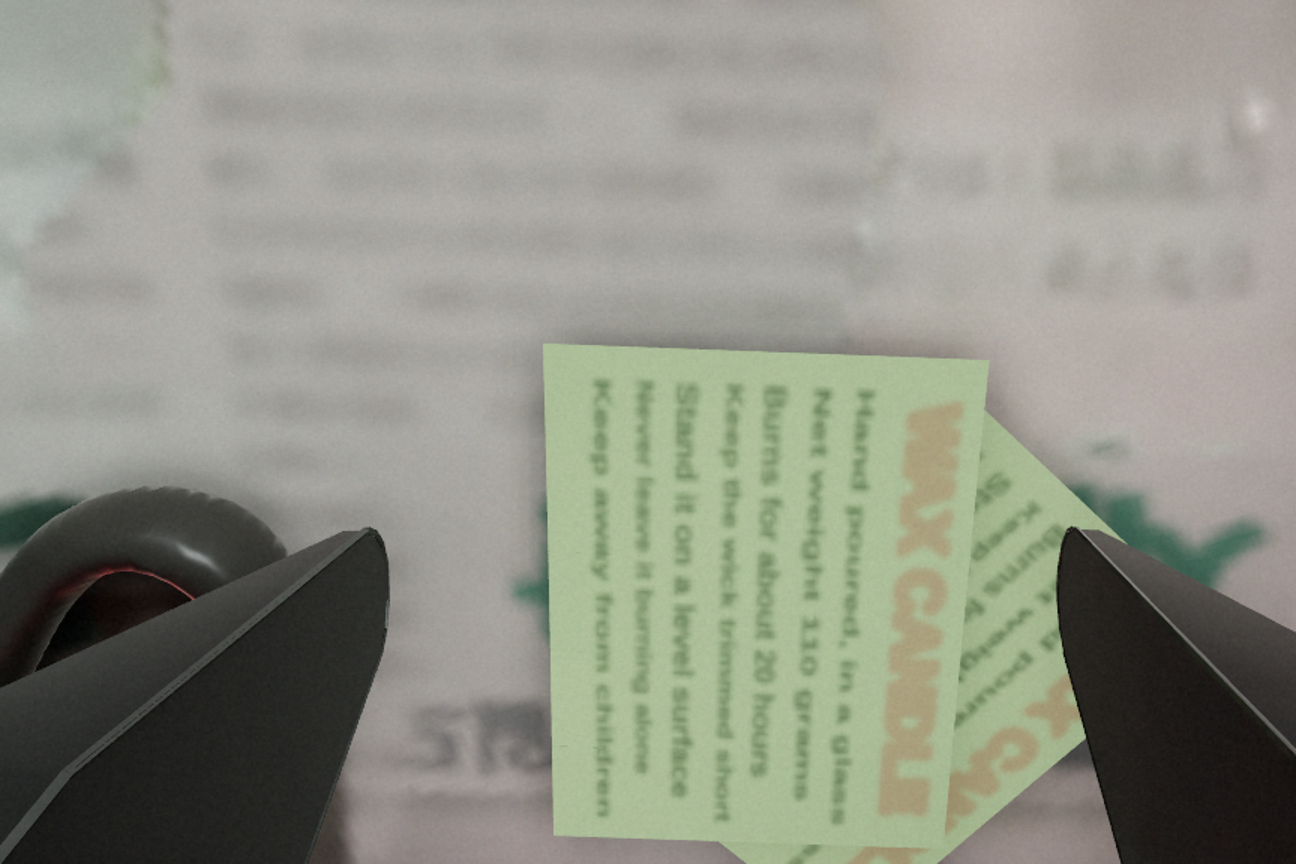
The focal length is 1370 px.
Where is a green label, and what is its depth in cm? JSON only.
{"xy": [801, 608], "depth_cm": 10.6}
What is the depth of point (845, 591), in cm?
10.5
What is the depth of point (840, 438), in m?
0.101
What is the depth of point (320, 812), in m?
0.067
